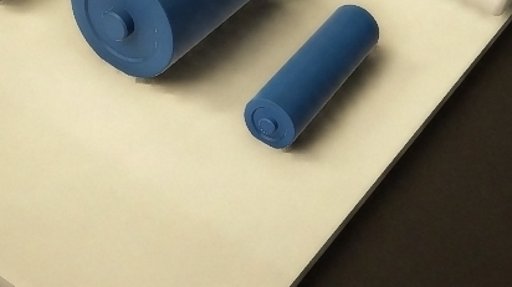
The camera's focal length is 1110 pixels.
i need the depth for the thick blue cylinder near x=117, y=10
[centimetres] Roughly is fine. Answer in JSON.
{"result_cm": 28}
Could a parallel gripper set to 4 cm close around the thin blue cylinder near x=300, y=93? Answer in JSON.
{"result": true}
